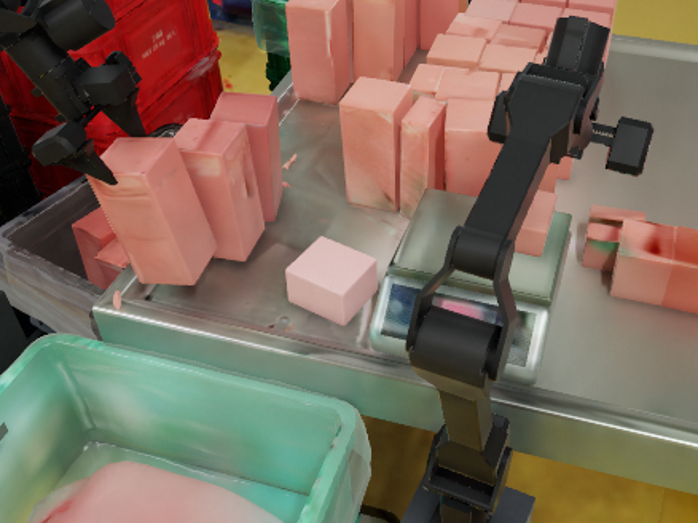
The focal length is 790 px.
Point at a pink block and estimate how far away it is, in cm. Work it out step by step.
Pixel: (172, 230)
Edge pixels: (119, 137), (193, 285)
Apparent size = sqrt((193 - 119)**2 + (285 - 137)**2) = 165 px
True size ~ 22.9 cm
Depth = focal length * true size / apparent size = 790 * 22.9 / 165 = 109.6 cm
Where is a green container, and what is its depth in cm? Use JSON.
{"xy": [11, 452], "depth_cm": 115.6}
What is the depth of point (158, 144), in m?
1.075
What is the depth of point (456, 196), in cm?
120.0
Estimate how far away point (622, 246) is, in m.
1.159
